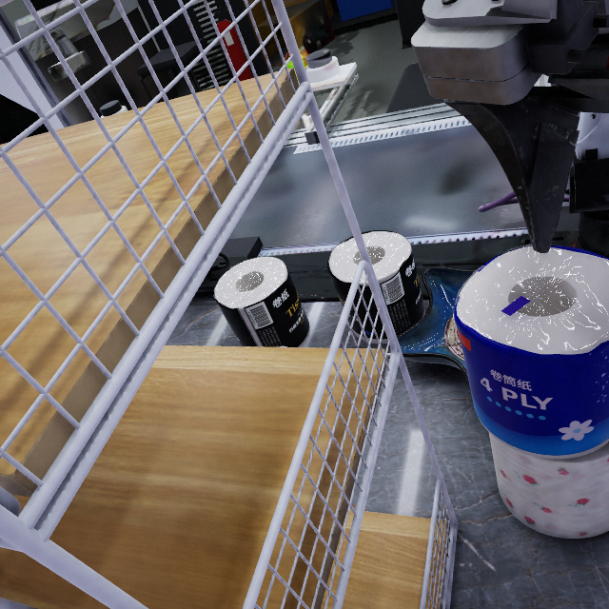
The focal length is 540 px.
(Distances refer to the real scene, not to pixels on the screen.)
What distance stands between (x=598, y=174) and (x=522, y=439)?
12.09 inches

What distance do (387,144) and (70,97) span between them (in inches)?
40.41

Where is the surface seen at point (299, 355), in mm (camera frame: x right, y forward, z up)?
(-3, 342, -32)

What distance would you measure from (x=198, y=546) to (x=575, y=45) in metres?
0.262

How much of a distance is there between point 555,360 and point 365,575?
0.266m

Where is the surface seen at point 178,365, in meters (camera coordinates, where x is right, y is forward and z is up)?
(-0.087, 0.372, -0.042)

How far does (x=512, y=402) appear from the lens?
14.14 inches

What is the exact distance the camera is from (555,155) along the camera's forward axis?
11.68 inches

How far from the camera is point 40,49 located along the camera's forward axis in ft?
4.217

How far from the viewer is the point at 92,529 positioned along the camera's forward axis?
0.293 m

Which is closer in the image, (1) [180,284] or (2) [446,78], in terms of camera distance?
(1) [180,284]

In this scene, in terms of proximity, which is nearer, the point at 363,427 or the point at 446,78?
the point at 446,78

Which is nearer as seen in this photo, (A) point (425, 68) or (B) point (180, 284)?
(B) point (180, 284)

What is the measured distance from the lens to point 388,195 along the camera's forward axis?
3.068 ft

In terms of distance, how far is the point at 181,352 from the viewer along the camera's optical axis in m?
0.382

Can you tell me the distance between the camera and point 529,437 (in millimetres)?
375

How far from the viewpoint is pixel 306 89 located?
0.740 feet
